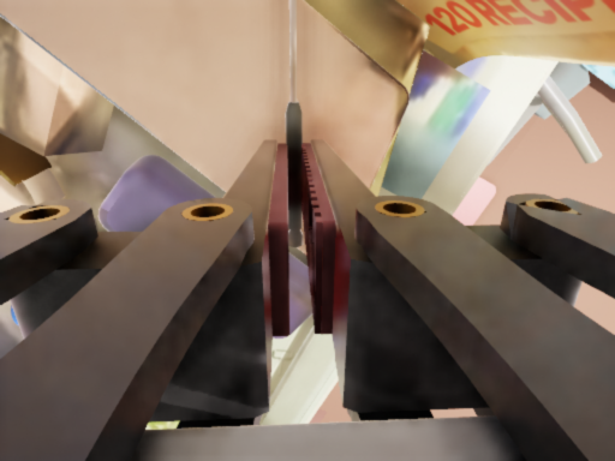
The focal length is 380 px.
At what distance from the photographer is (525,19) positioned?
97mm

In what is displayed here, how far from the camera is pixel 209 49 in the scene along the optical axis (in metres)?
0.116

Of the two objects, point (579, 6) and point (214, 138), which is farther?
point (214, 138)

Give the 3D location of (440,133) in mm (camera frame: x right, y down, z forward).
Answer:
(56, -41, 160)

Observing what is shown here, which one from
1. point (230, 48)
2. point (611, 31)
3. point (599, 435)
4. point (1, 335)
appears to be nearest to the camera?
point (599, 435)

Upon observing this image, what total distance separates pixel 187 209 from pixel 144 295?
1.9cm

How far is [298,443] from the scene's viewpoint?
23 millimetres

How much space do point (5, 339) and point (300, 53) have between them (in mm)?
185

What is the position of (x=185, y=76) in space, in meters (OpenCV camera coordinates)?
(-0.038, -0.048, 0.118)

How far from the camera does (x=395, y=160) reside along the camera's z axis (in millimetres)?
162

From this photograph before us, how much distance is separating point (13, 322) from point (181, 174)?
0.103 meters

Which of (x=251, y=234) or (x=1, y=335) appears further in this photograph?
(x=1, y=335)

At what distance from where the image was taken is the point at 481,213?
1.331 m

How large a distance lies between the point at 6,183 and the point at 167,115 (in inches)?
3.48

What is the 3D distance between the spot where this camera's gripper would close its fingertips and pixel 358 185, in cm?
5.3

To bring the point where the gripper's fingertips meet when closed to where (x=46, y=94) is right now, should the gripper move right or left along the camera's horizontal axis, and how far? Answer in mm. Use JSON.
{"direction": "left", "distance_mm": 84}

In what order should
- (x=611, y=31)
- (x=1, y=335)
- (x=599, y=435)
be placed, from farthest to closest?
(x=1, y=335) → (x=611, y=31) → (x=599, y=435)

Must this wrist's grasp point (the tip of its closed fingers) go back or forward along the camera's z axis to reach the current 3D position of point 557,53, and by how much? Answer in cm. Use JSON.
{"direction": "back", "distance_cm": 2.3}

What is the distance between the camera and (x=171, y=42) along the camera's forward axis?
0.378 feet

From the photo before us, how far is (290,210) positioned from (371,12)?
0.071 meters

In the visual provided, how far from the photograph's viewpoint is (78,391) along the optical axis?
0.020m

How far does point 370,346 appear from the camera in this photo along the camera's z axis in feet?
0.159

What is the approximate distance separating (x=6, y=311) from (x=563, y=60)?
232 millimetres

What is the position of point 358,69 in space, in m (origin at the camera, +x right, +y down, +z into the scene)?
(0.016, -0.051, 0.121)

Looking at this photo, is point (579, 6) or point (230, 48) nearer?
point (579, 6)

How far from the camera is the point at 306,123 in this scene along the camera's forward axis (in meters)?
0.125

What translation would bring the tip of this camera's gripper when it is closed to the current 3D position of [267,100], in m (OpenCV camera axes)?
(-0.009, -0.025, -0.001)
